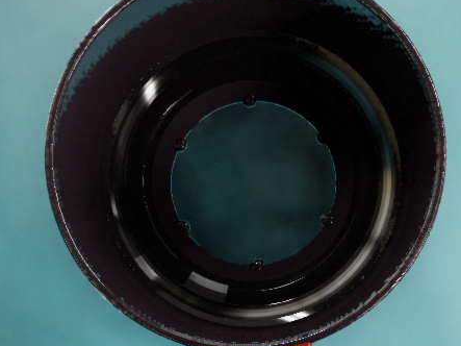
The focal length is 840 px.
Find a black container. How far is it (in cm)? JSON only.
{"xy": [307, 41], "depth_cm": 18.9}
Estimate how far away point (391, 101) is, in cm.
18.1
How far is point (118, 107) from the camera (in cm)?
18.8
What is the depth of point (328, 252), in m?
0.189
